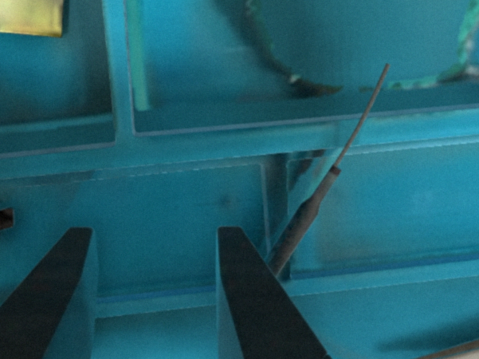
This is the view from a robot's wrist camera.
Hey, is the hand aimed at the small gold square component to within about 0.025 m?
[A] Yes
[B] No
[B]
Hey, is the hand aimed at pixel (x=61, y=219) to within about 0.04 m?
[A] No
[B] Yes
[B]
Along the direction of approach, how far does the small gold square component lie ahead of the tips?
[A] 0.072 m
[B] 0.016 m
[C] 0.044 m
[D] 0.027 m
[C]
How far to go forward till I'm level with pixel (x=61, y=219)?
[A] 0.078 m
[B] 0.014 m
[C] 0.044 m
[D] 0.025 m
[D]
